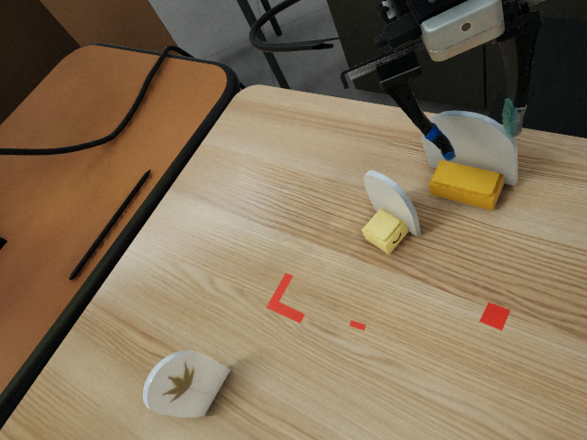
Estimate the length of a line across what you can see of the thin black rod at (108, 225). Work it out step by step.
True span: about 17.2 cm
Endpoints: (70, 279), (150, 169)
Span in pixels = sqrt((150 - 70)^2 + (279 - 169)^2) = 136 px
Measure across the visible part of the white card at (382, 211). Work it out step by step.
True span: about 7.3 cm
Endpoints: (363, 181), (401, 240)
Span in pixels = sqrt((401 - 363)^2 + (240 - 181)^2) = 70 px
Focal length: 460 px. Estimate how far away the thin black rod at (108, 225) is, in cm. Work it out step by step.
Distance from the camera = focal length * true span / span in pixels = 460 * 17.2 / 136 = 58.2 cm
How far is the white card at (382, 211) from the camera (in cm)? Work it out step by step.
Distance from the camera = focal length * true span / span in pixels = 460 * 7.3 / 70 = 48.0 cm
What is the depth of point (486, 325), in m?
0.399
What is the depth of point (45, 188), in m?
0.699
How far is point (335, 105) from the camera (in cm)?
60.2
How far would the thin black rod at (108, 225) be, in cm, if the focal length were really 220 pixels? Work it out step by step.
Distance from the camera = focal length * true span / span in pixels = 220 * 17.2 / 136 = 27.8 cm
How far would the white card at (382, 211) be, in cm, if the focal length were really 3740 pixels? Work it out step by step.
Distance from the camera = focal length * true span / span in pixels = 3740 * 7.3 / 70 = 390.0 cm
